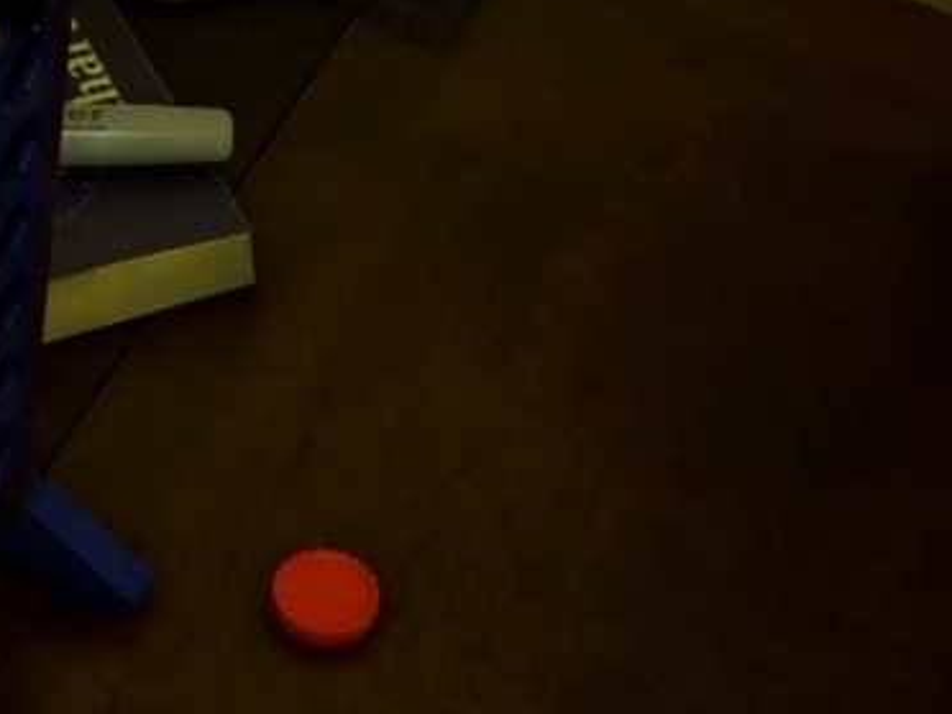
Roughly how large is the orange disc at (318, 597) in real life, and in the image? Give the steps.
Physical size: about 3.1 cm
Opposite edges: (271, 597), (378, 597)
Size in pixels = 378 - 271 = 107 px
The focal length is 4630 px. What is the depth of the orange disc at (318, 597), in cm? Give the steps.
Depth = focal length * physical size / size in pixels = 4630 * 3.1 / 107 = 134.1 cm
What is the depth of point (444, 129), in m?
1.502
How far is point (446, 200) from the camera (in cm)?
147.9
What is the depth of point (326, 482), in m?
1.393
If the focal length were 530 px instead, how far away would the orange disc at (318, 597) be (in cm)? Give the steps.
Depth = focal length * physical size / size in pixels = 530 * 3.1 / 107 = 15.4 cm
